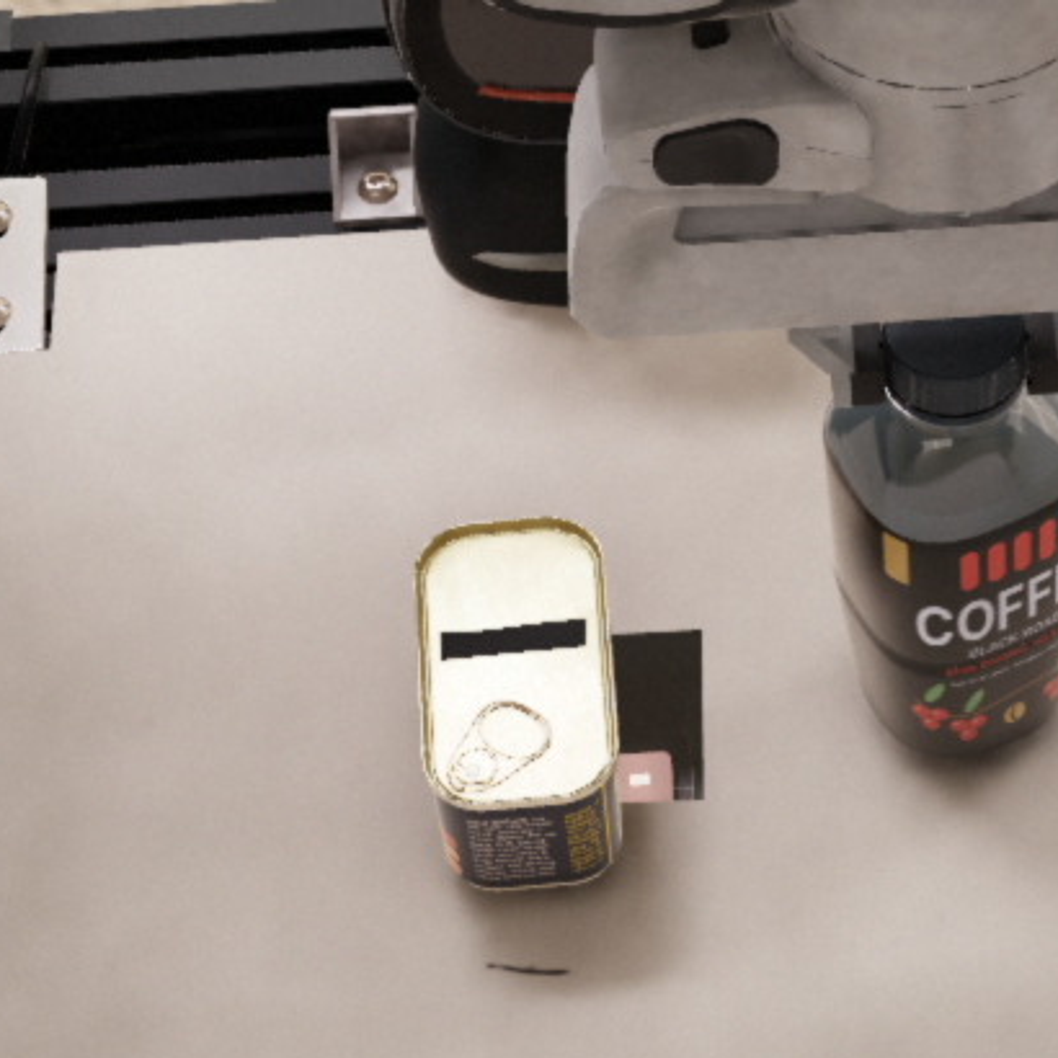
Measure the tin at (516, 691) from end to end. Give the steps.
True size ≈ 10.9 cm
Endpoints: (507, 519), (527, 887)
Apparent size = √((527 − 507)² + (887 − 519)²) = 369 px
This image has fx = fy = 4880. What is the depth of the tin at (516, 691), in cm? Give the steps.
Distance from the camera = focal length × true size / apparent size = 4880 × 10.9 / 369 = 144.2 cm
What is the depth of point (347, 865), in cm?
141.5
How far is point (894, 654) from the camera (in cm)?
137.6
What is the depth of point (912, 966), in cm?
138.3
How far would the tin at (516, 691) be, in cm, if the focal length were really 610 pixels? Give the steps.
Distance from the camera = focal length × true size / apparent size = 610 × 10.9 / 369 = 18.0 cm
